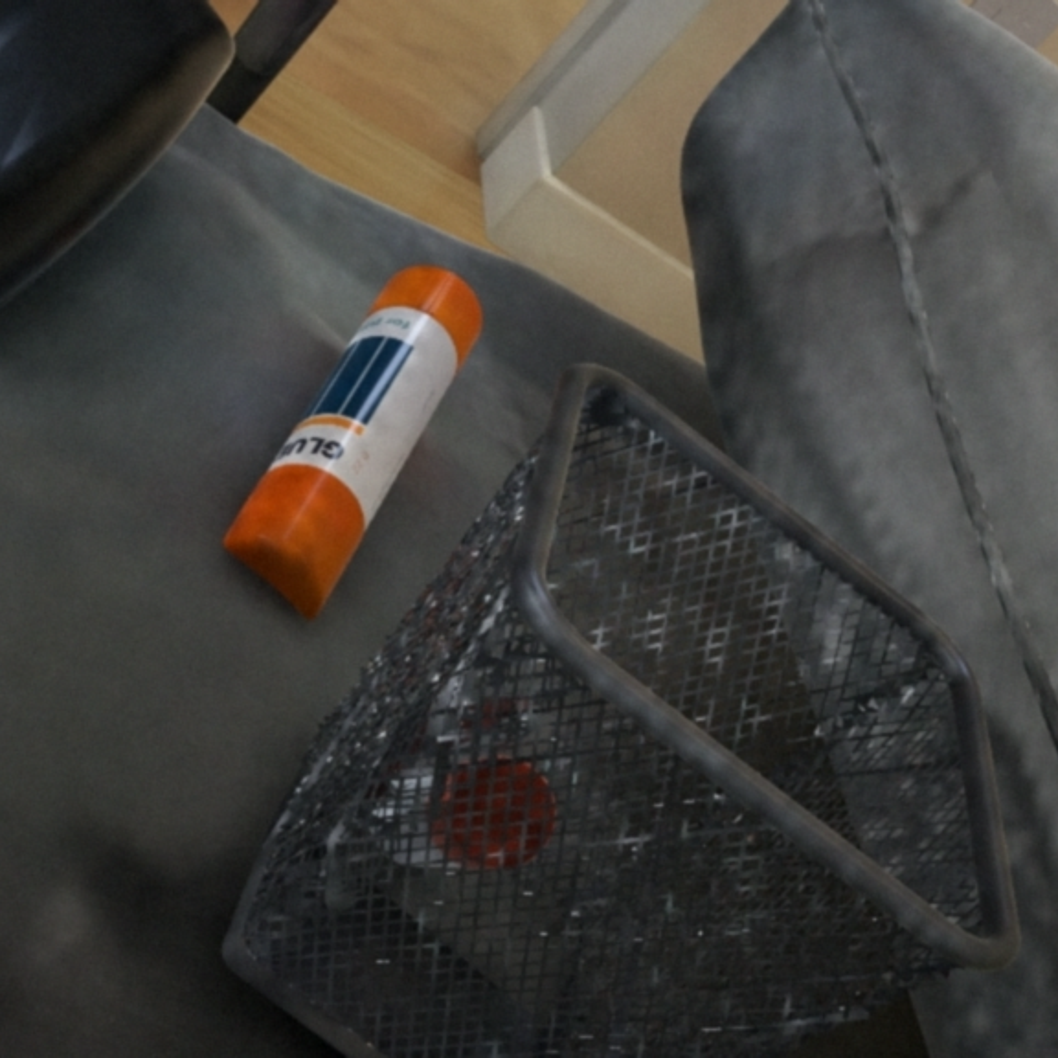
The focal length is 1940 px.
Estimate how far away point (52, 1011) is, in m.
0.33
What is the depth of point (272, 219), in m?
0.55
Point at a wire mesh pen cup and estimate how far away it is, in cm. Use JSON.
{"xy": [287, 908], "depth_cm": 32.9}
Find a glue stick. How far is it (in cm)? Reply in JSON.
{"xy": [366, 403], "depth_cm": 44.6}
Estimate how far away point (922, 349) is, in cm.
44.5
